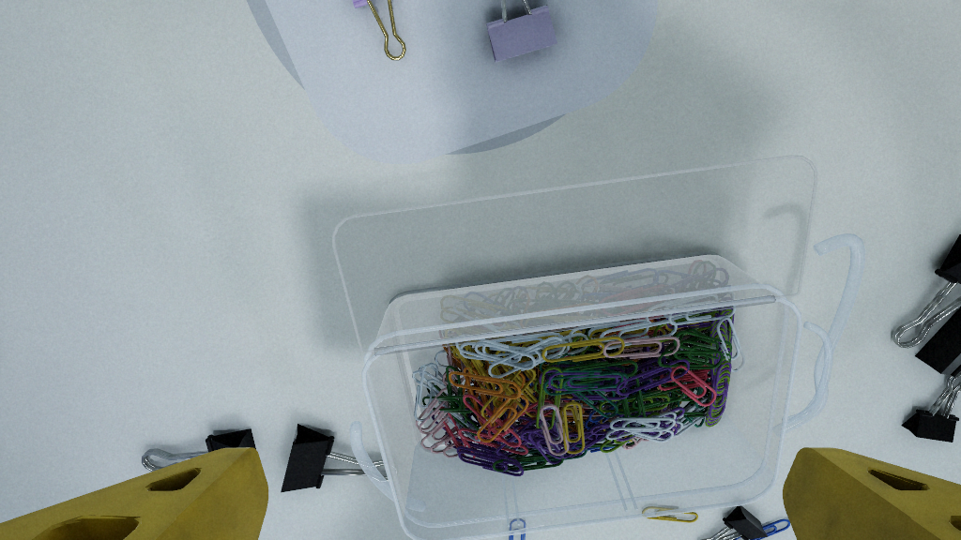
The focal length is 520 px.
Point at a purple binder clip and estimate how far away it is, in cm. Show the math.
Position in the image: (507, 43)
Opposite edges: (488, 34), (550, 18)
Apparent size = √((550 − 488)² + (34 − 18)²) = 64 px
Actual size ≈ 2.0 cm
Distance = focal length × actual size / apparent size = 520 × 2.0 / 64 = 16.2 cm
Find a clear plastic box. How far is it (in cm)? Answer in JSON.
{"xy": [503, 263], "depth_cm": 15.0}
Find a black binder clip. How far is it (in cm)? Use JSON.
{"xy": [922, 423], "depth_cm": 23.6}
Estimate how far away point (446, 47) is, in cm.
16.6
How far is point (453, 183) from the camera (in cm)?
18.6
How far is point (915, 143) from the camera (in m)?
0.188
